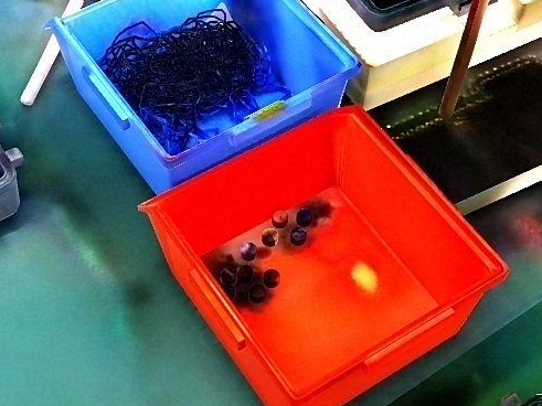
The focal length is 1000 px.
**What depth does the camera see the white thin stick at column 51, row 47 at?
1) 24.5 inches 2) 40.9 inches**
1) 24.5 inches

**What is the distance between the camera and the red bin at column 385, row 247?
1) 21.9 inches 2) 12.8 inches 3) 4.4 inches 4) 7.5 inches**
1) 21.9 inches

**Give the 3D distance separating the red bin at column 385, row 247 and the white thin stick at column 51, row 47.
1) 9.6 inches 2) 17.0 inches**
1) 9.6 inches

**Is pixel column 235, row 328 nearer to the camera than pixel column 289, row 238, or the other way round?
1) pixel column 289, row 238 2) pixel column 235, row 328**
2) pixel column 235, row 328

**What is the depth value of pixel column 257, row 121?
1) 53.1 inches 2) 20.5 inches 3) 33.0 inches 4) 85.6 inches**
2) 20.5 inches

